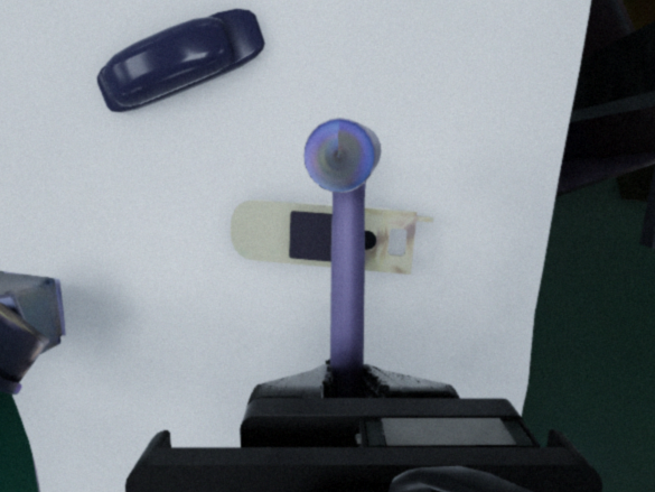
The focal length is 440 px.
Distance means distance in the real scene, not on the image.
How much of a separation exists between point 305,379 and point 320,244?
10.7 centimetres

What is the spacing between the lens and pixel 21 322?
7.58 inches

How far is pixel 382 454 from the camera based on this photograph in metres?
0.094

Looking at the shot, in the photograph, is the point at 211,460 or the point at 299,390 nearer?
the point at 211,460

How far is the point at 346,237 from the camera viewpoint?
154 mm

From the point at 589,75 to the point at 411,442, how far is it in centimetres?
37.5

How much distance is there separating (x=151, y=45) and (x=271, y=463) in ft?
0.695

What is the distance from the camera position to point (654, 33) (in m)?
0.274

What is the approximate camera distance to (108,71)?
236 millimetres

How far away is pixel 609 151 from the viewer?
697 millimetres

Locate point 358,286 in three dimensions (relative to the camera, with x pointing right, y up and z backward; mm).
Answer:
(11, -15, -160)

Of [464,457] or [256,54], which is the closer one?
[464,457]

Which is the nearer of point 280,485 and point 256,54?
point 280,485

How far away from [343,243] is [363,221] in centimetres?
1.1

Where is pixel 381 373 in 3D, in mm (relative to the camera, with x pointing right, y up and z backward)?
(19, -44, -150)

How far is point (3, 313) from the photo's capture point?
19.0 centimetres

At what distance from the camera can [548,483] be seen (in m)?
0.092
